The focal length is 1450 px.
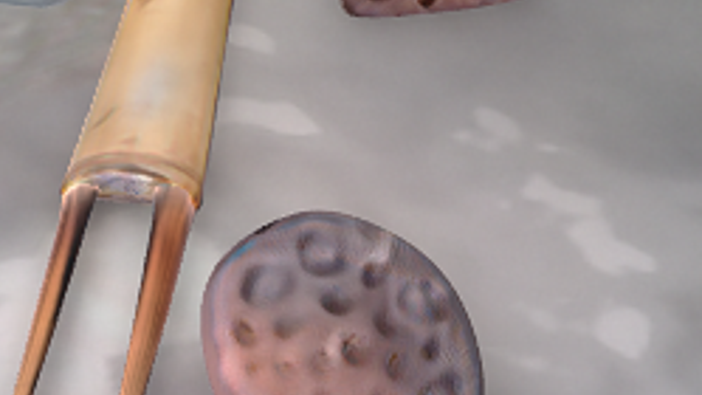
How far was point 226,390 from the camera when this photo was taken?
0.38 meters

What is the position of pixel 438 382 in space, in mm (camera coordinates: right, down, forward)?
(23, 49, 391)

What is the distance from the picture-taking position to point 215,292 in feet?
1.27

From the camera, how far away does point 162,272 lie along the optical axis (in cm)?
42.7

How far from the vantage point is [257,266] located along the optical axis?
1.285 feet

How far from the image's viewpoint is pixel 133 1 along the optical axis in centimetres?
53.9

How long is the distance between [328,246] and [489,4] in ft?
0.63

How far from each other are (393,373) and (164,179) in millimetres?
107

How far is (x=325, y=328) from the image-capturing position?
0.39 metres

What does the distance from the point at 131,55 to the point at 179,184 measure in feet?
0.24

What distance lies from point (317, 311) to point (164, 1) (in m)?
0.19

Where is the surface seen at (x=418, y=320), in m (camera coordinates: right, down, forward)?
(0.018, 0.033, 0.398)

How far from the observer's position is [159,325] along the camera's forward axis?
0.41m

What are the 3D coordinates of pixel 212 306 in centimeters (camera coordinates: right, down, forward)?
(-3.7, 2.9, 38.4)

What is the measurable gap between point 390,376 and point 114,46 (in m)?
0.19

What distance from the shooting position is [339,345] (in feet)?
1.26

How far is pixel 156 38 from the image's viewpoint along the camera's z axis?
0.51m
